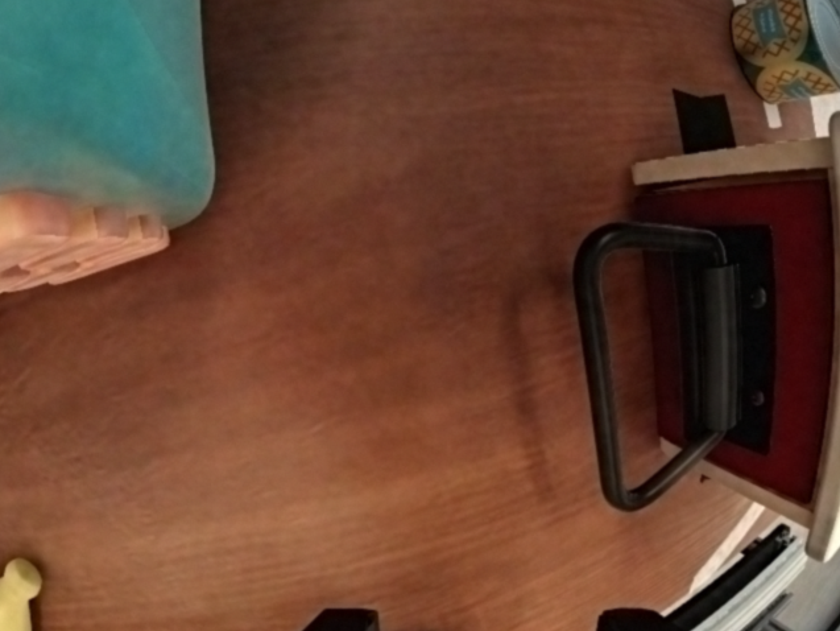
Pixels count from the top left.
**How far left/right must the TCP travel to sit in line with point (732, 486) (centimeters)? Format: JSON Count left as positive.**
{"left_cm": -10.3}

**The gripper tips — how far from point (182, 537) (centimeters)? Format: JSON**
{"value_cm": 11.2}

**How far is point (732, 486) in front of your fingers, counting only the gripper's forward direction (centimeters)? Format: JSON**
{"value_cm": 6.6}

